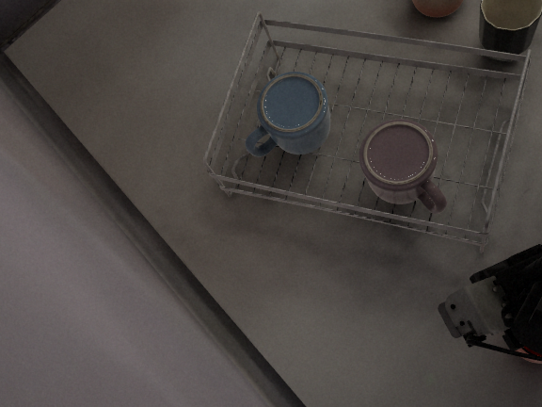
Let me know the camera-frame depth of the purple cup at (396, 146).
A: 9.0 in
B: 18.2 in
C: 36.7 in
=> C
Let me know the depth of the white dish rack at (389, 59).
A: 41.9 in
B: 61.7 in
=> A
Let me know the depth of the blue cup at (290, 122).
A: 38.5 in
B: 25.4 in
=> A
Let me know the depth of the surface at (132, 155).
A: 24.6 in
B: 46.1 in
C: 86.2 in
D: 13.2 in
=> B
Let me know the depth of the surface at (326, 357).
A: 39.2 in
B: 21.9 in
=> A
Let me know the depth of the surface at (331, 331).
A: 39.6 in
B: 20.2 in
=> A
